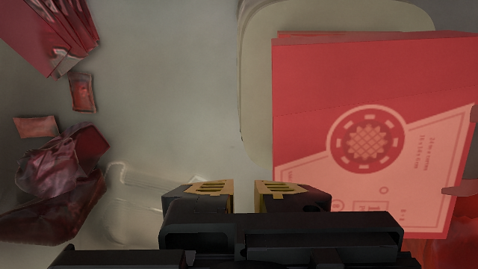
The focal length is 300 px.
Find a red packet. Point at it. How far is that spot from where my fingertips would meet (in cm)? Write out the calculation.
Where the fingertips would meet: at (243, 192), depth: about 17.7 cm
Red packet: at (84, 105), depth: about 72.4 cm
Forward = object depth - fingertip depth = 72.4 - 17.7 = 54.7 cm
Right of the fingertips: about -37.5 cm
Down from the fingertips: about -10.3 cm
Straight-line distance = sqrt(forward^2 + right^2 + down^2) = sqrt(54.7^2 + (-37.5)^2 + (-10.3)^2) = 67.1 cm
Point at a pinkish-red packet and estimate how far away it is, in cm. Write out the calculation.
Position in the image: (47, 130)
Edge pixels: (35, 118), (36, 136)
Apparent size = sqrt((36 - 35)^2 + (136 - 118)^2) = 18 px
Physical size: about 4.7 cm
Distance = focal length * physical size / apparent size = 300 * 4.7 / 18 = 78.3 cm
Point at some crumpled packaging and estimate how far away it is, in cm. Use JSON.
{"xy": [53, 170], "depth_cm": 65.3}
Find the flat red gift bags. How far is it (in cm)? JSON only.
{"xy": [46, 53], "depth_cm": 65.5}
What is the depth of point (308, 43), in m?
0.201
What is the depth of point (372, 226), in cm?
8.5
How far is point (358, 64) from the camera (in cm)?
20.1
